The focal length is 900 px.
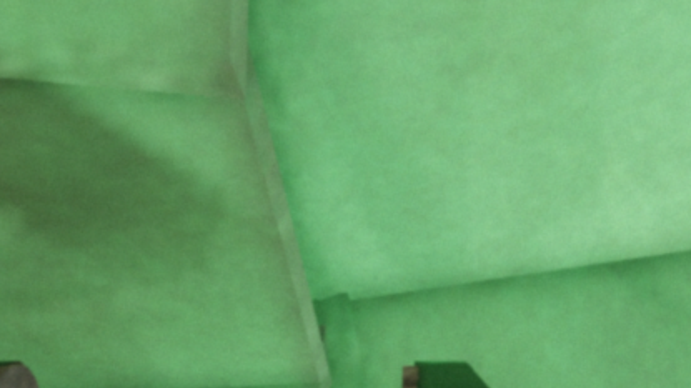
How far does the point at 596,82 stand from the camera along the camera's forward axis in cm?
10.8

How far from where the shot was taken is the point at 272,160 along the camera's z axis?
94mm

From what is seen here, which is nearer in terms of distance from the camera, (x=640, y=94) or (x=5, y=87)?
(x=5, y=87)

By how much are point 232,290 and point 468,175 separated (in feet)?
0.113

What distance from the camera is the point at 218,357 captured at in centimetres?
12.5

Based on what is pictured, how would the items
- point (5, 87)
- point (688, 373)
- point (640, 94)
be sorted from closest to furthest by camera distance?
point (5, 87) < point (640, 94) < point (688, 373)

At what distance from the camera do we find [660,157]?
12.2cm

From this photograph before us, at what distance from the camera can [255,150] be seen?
91mm

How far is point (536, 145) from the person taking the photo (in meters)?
0.116

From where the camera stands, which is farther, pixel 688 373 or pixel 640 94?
pixel 688 373

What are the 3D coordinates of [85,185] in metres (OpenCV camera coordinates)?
(-0.027, -0.001, 0.095)

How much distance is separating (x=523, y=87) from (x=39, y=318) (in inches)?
2.63

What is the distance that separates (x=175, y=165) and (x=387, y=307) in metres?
0.058

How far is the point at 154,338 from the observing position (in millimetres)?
121

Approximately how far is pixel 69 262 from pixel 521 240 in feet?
0.212

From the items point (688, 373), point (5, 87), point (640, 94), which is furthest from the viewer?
point (688, 373)

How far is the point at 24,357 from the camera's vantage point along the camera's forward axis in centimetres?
12.5

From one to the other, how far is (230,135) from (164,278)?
28 mm

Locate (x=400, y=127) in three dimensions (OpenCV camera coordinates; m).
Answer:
(0.007, -0.008, 0.110)

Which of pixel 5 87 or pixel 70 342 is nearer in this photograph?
pixel 5 87

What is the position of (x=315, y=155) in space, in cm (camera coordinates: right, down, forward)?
(-0.4, -0.5, 11.2)

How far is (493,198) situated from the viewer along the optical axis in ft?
0.410

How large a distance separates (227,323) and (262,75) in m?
0.035
